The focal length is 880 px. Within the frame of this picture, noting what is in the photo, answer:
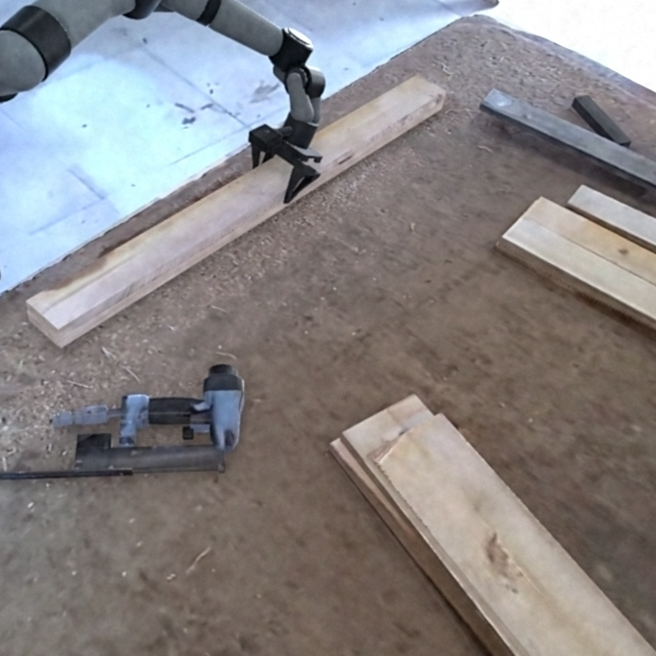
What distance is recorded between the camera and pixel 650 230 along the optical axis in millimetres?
1614

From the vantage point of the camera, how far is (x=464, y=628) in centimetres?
111.3

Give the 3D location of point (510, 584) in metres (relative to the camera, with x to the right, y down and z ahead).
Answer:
(0.234, 0.328, 1.110)

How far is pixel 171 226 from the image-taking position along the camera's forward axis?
4.789ft

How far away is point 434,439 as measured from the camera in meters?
1.244

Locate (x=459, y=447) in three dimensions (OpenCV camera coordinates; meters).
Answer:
(0.187, 0.170, 1.239)

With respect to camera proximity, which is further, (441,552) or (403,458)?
(403,458)

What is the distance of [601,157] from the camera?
67.96 inches

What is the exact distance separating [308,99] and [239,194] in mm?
201

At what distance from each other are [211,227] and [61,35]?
14.71 inches

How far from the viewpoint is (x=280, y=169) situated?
5.217ft

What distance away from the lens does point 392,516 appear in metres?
1.207

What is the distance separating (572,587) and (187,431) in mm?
569

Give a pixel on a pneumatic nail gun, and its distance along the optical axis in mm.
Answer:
(142, 412), 1260 mm

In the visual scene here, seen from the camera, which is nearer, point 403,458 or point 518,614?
point 518,614

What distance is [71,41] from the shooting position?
1.279m

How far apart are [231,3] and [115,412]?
69.4 centimetres

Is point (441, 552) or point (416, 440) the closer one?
point (441, 552)
